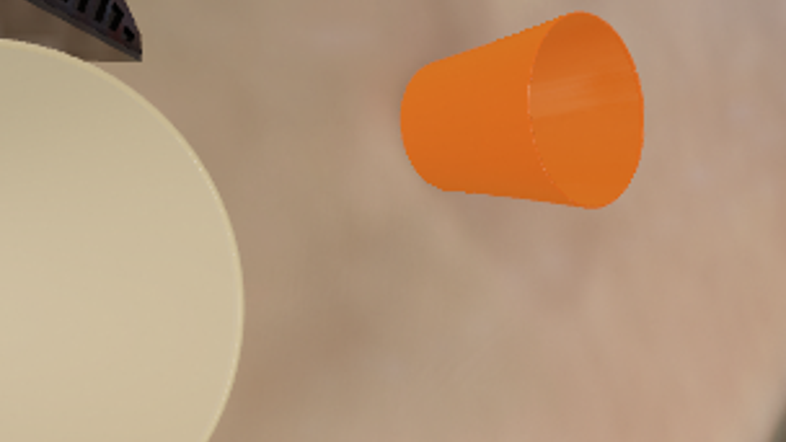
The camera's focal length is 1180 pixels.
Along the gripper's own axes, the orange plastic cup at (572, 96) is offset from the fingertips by 6.9 centimetres to the right, 9.7 centimetres up and 33.2 centimetres forward.
